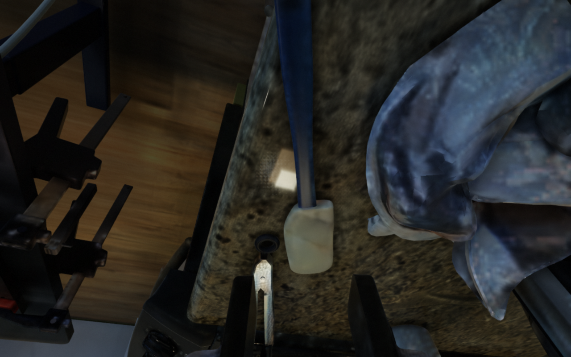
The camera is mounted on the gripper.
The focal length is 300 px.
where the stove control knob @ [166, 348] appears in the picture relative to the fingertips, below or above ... below
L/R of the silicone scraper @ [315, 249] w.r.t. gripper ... right
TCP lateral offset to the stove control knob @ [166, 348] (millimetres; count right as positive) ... -179
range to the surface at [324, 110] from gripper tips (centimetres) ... 11.1
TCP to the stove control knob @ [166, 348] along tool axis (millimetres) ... 187
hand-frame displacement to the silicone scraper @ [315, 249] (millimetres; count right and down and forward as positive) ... [20, 89, 126]
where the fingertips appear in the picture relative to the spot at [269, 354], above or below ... above
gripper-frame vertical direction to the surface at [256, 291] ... down
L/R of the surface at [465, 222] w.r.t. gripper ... right
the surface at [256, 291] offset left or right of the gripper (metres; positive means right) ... -0.035
